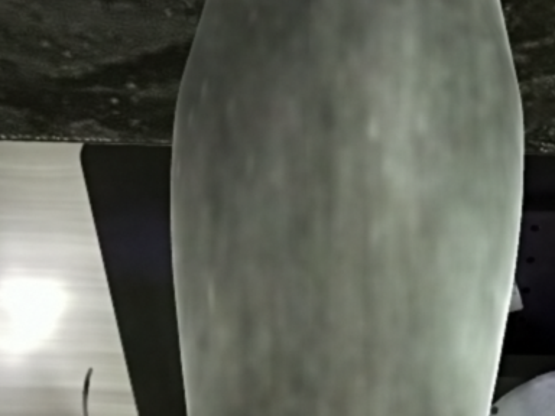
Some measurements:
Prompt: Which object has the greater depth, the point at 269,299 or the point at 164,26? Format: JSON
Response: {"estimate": "point at 164,26"}

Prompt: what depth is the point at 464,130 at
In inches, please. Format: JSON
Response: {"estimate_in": 5.9}

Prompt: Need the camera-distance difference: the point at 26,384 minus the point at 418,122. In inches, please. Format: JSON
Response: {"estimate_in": 66.4}

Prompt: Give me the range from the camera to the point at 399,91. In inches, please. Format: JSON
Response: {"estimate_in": 5.8}

